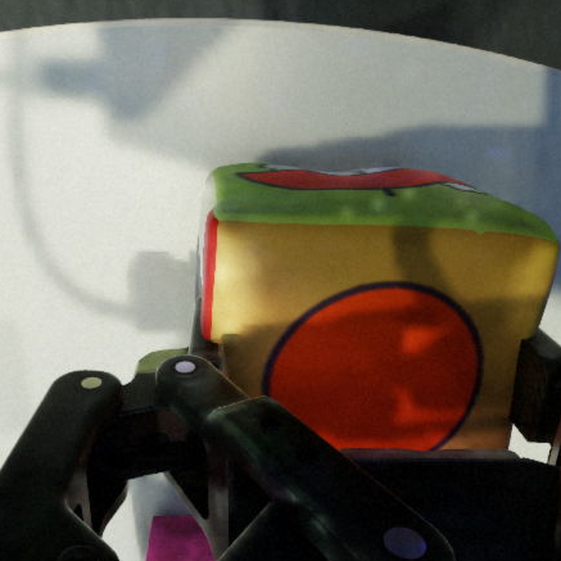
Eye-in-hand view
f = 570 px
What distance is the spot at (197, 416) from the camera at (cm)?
10 cm.

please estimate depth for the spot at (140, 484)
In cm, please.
25 cm.

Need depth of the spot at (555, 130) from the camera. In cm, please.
22 cm.

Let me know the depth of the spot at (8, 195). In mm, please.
203 mm.

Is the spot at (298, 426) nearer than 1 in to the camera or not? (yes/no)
No.

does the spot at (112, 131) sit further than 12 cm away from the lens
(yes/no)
Yes.

